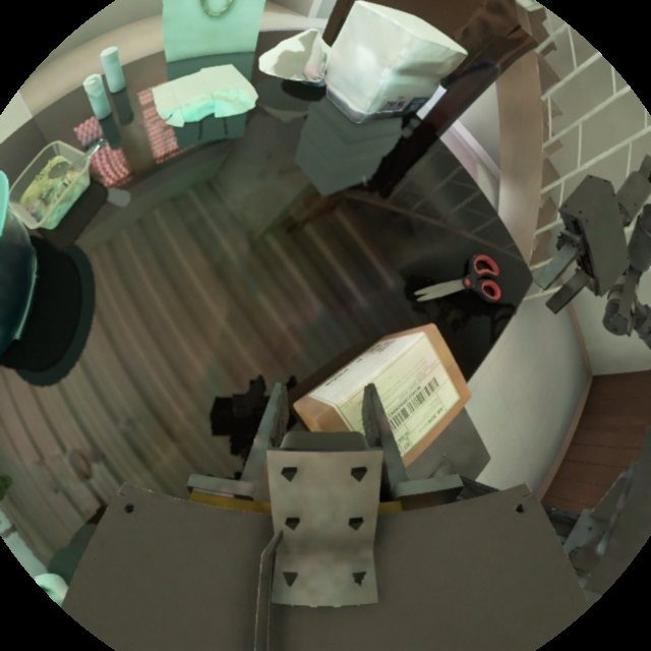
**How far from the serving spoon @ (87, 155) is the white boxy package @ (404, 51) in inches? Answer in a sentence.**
A string stretched from the white boxy package @ (404, 51) to the serving spoon @ (87, 155) would measure 16.4 inches.

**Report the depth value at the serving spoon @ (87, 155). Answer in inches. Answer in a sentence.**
The estimated depth of the serving spoon @ (87, 155) from the camera is 7.3 inches.

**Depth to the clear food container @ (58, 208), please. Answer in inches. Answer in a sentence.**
In this image, the depth of the clear food container @ (58, 208) is roughly 7.3 inches.

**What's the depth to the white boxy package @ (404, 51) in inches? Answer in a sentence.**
The distance between the lens and the white boxy package @ (404, 51) is 7.8 inches.

